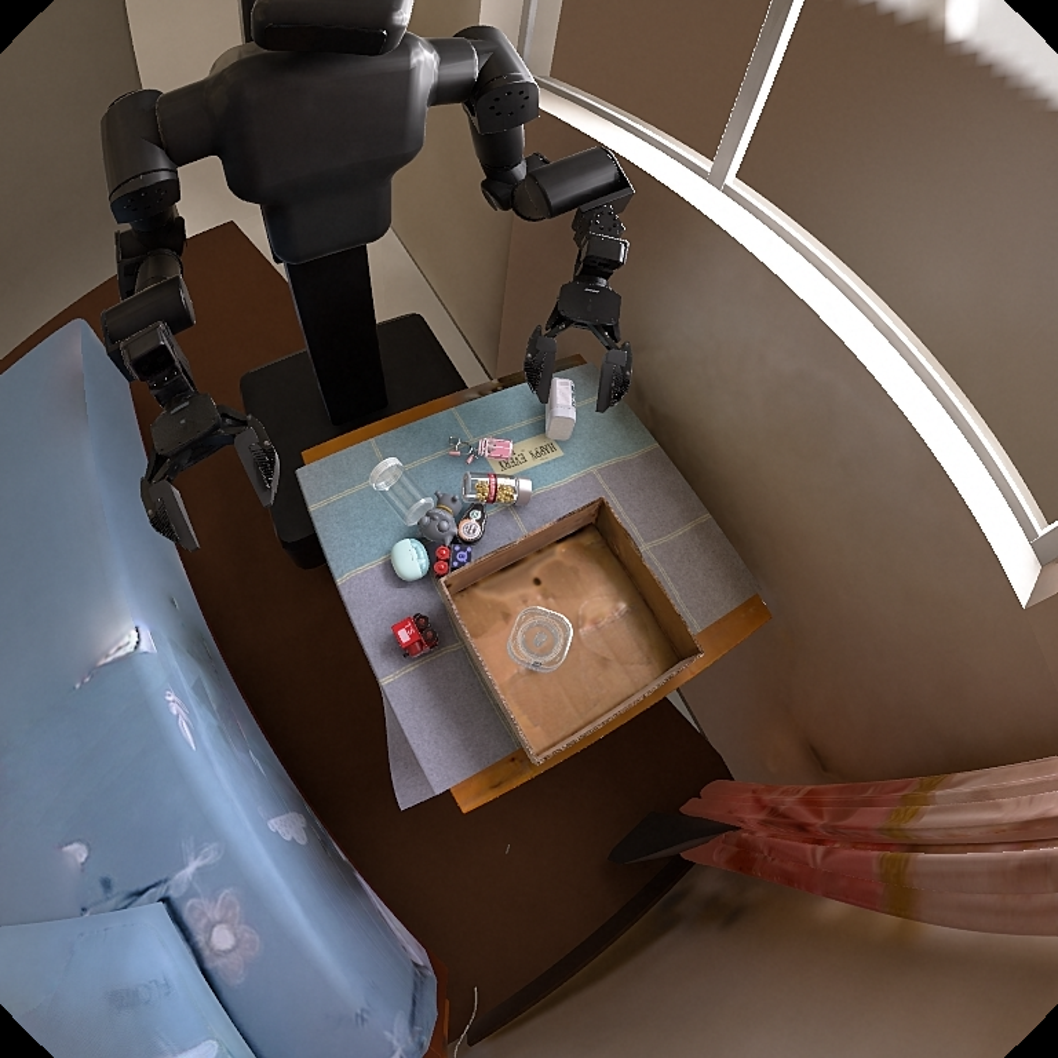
how wide is the clear plastic container near <544, 646>, more than 4 in?
Answer: no
Camera-to-clear plastic cylinder bottle near <400, 486> range in inches?
Answer: roughly 25.6 in
How far into the scene is the clear plastic container near <544, 646>, counting from the camera in inches?
Answer: roughly 22.8 in
please estimate depth for the gray toy figurine near <438, 522>
Use inches.
Answer: roughly 25.4 in
